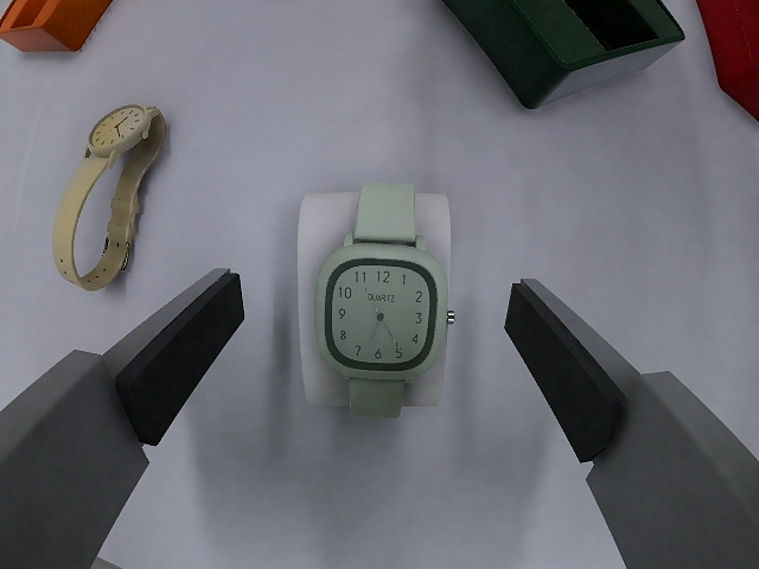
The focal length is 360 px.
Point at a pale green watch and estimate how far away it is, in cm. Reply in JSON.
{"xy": [395, 288], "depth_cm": 8.8}
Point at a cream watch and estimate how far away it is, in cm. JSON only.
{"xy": [145, 123], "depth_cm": 11.5}
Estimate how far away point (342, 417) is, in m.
0.141
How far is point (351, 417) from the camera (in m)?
0.141
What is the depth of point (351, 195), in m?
0.101
